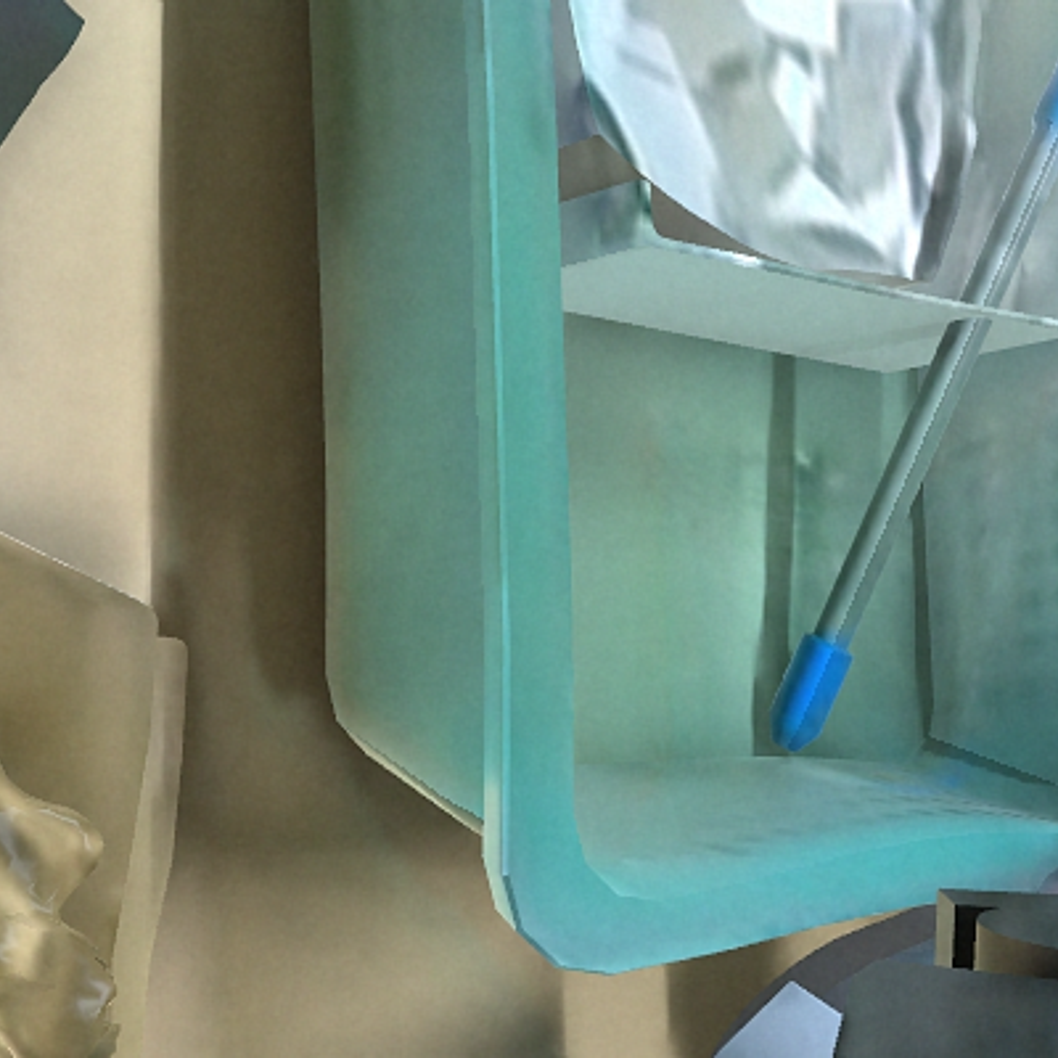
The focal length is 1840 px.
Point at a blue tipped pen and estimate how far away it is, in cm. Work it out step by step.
Position in the image: (808, 681)
Edges: (783, 747), (971, 317)
Size in pixels = sqrt((971 - 783)^2 + (747 - 317)^2) = 469 px
True size ≈ 8.4 cm
Depth = focal length * true size / size in pixels = 1840 * 8.4 / 469 = 33.0 cm
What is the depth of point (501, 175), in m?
0.233
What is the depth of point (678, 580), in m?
0.327
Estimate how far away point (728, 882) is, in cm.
24.9
